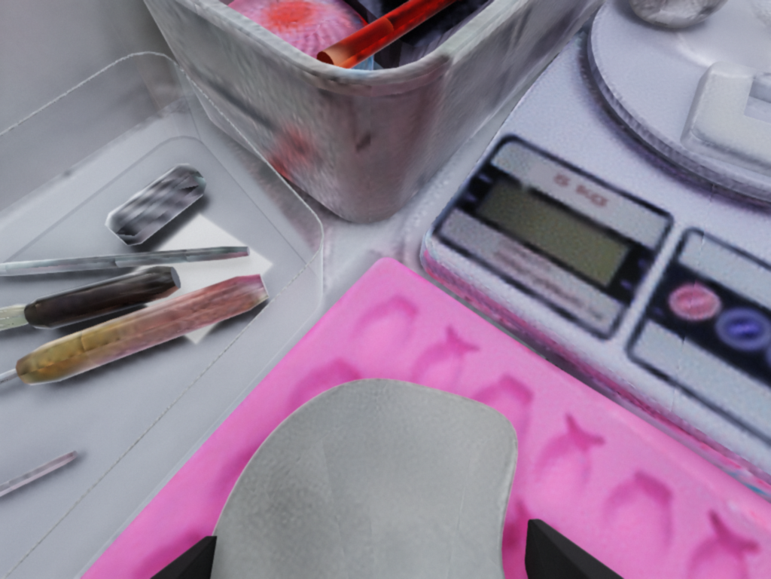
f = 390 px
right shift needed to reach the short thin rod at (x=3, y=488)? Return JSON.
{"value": false}
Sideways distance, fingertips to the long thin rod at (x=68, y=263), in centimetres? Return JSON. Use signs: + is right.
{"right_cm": -10.3}
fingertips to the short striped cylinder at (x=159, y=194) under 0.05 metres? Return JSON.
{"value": false}
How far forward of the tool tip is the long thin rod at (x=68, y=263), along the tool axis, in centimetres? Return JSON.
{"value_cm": 5.1}
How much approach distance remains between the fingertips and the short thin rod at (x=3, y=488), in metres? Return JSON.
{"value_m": 0.011}
